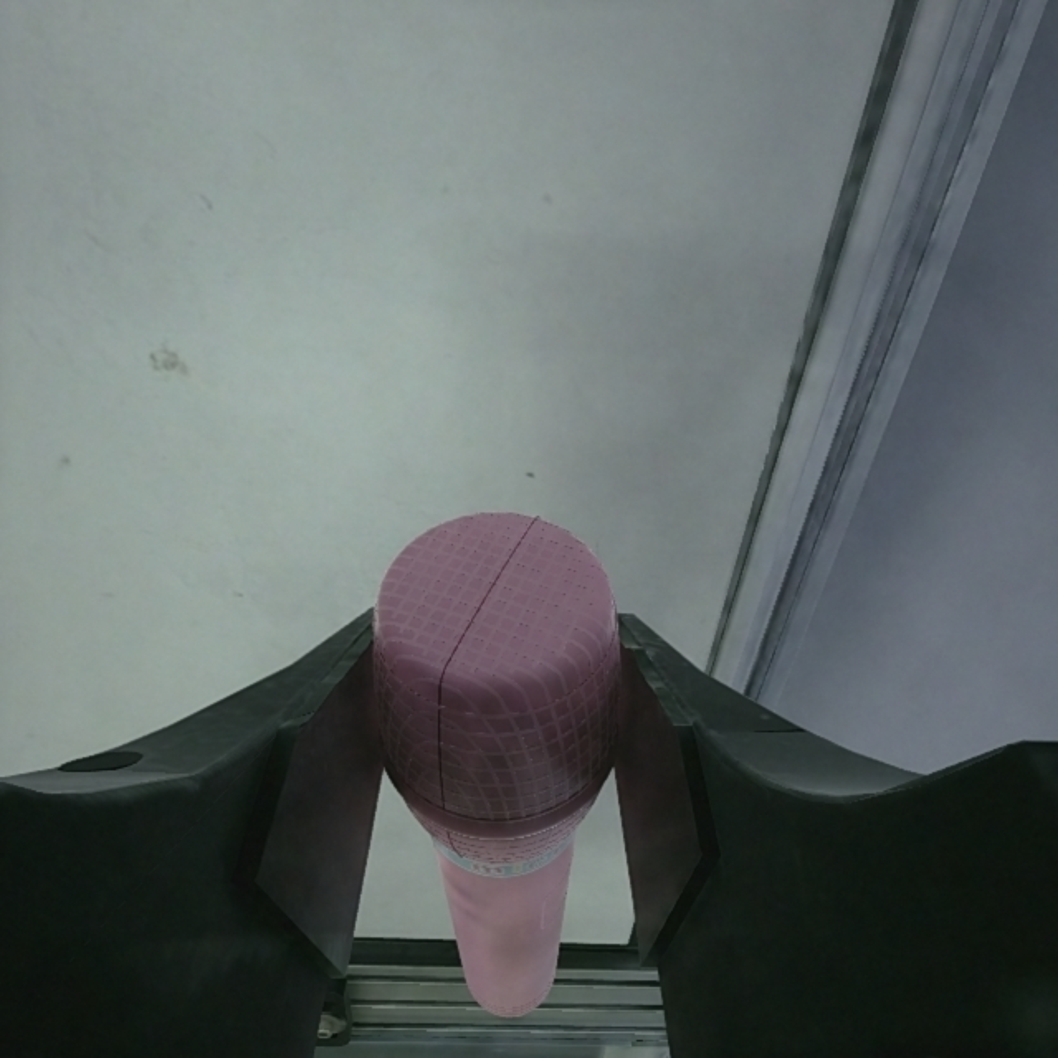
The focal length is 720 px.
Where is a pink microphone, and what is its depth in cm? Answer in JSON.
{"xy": [500, 748], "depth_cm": 10.4}
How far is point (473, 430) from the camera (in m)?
0.222
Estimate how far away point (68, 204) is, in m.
0.185
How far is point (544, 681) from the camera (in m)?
0.099
